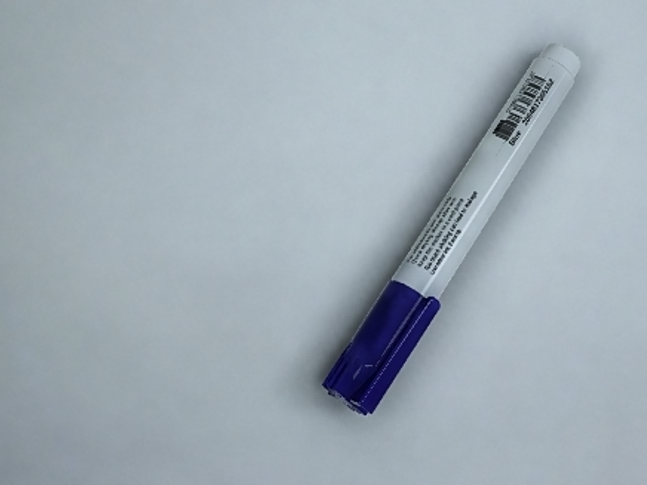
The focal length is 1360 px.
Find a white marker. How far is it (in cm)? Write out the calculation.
Position in the image: (444, 232)
Opposite edges: (470, 157), (510, 183)
Size in pixels = √((510 - 470)² + (183 - 157)²) = 48 px
Physical size ≈ 1.4 cm
Distance = focal length · physical size / size in pixels = 1360 · 1.4 / 48 = 39.7 cm
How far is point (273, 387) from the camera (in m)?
0.399
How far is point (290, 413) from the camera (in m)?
0.398
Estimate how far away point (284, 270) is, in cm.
40.7
